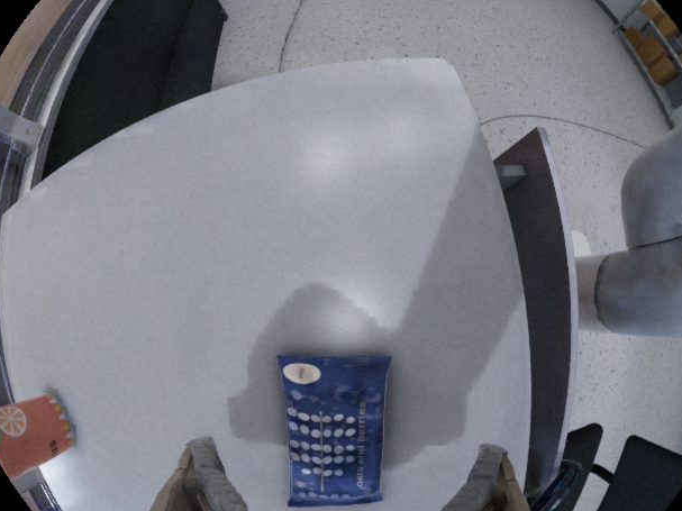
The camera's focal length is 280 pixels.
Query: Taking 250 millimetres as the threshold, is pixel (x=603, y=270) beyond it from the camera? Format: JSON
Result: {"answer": true}
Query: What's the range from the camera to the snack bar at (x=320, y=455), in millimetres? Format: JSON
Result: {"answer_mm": 138}
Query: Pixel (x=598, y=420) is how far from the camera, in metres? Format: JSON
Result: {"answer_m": 0.869}
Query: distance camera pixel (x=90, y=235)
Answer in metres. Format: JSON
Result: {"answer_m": 0.176}
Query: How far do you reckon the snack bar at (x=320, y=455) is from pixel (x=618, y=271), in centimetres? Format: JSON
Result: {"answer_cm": 50.1}
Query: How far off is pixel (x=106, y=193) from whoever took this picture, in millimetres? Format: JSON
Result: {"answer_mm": 180}
